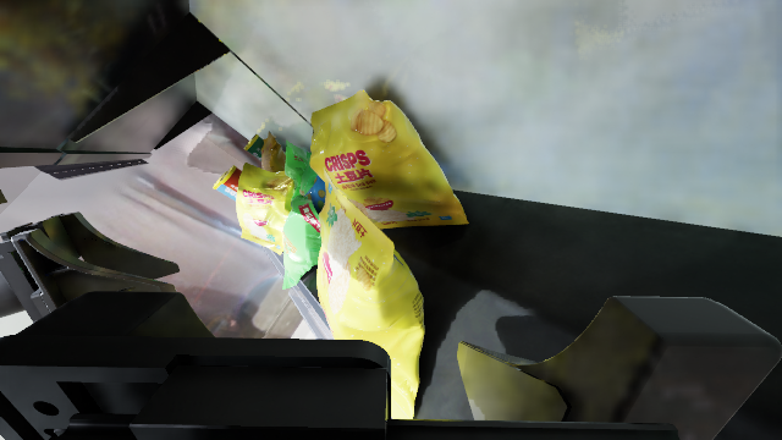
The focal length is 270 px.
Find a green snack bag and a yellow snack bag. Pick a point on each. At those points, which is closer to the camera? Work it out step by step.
Green snack bag: at (296, 264), depth ≈ 56.5 cm
Yellow snack bag: at (372, 306), depth ≈ 22.1 cm
Depths: 22.1 < 56.5
Answer: yellow snack bag
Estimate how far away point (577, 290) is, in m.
0.247
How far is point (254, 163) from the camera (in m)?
1.332
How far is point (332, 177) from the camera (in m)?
0.385
